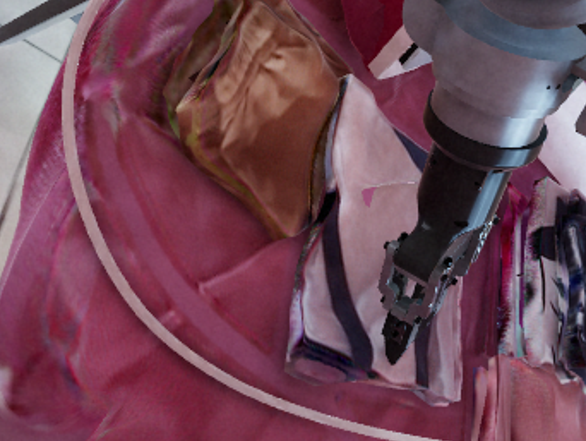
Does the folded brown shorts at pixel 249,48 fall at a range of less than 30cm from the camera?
Nope.
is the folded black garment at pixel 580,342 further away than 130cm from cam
Nope.
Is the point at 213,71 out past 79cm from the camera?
Nope.
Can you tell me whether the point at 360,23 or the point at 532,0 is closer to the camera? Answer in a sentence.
Between the point at 532,0 and the point at 360,23, the nearer to the camera turns out to be the point at 532,0.
